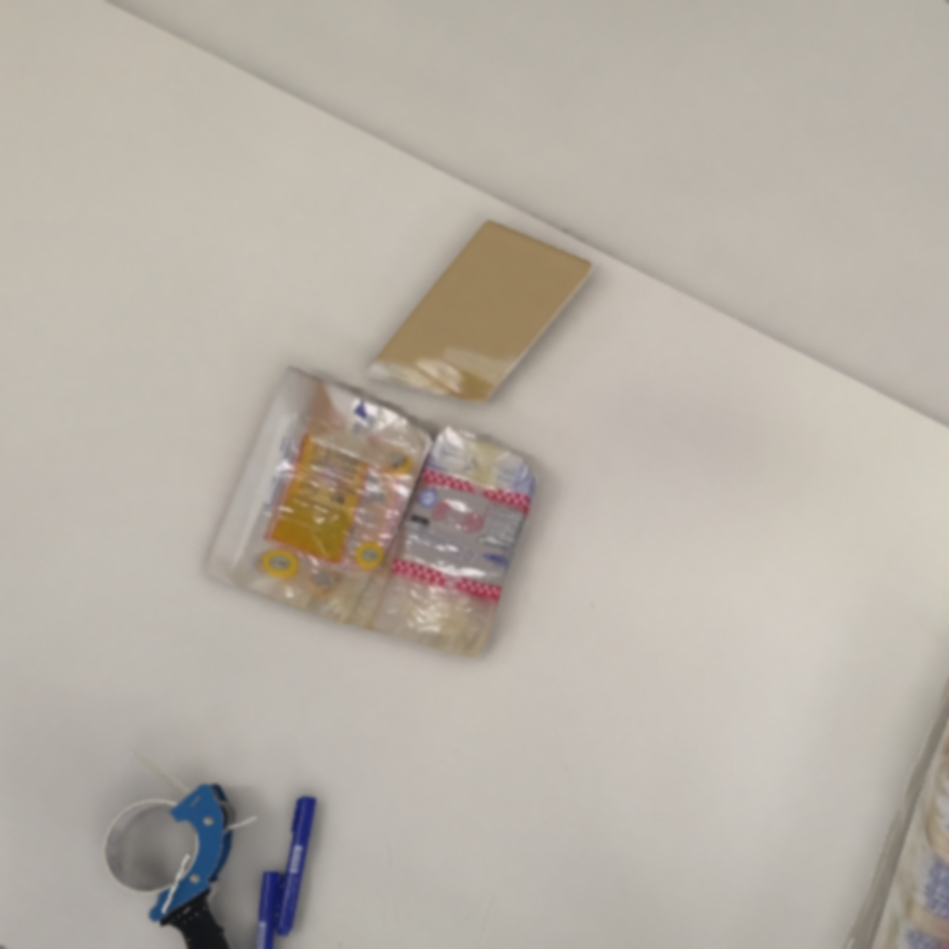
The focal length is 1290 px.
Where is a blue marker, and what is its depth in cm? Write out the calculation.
Pixel: (295, 853)
Edge pixels: (282, 934), (301, 838)
Apparent size = √((301 − 282)² + (934 − 838)²) = 98 px
Real size ≈ 9.2 cm
Distance from the camera = focal length × real size ÷ apparent size = 1290 × 9.2 ÷ 98 = 121.1 cm
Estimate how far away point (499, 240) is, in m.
1.440
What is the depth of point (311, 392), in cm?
136.0
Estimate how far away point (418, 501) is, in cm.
136.4
